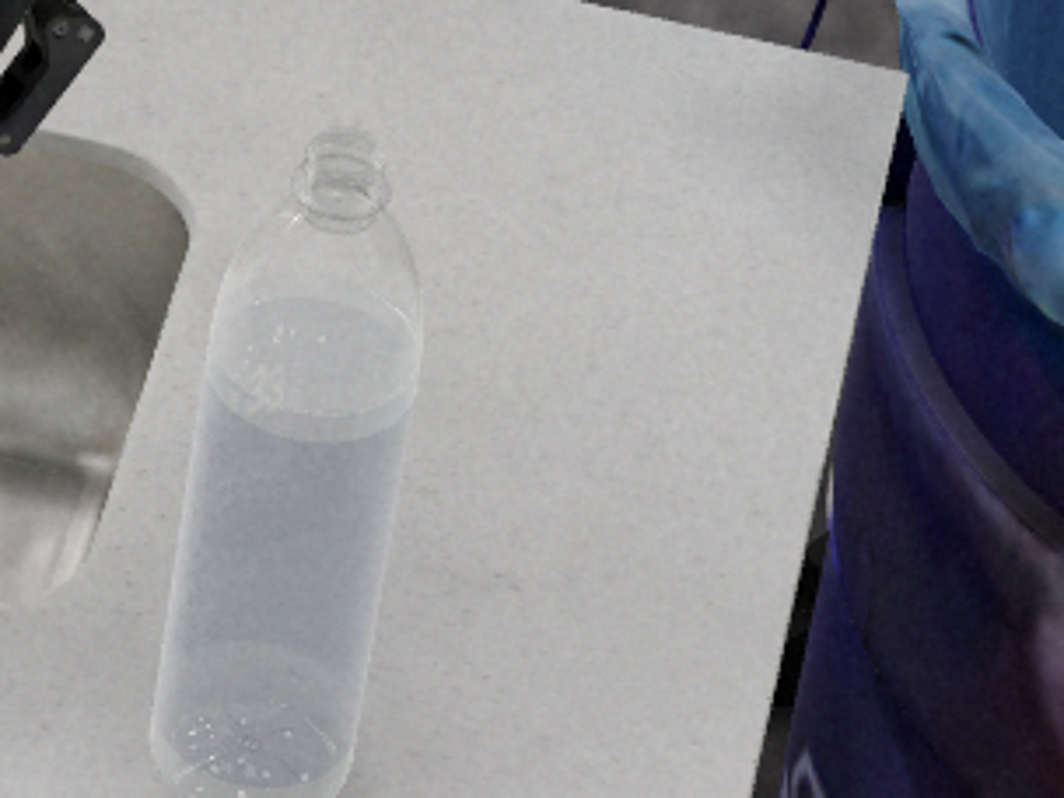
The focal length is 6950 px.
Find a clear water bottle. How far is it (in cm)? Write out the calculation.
Position in the image: (281, 400)
Endpoints: (193, 450), (401, 482)
Apparent size = √((401 − 193)² + (482 − 450)²) = 210 px
Actual size ≈ 7.1 cm
Distance = focal length × actual size / apparent size = 6950 × 7.1 / 210 = 235.0 cm
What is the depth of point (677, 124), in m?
2.76
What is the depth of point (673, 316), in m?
2.67
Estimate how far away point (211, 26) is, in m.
2.79
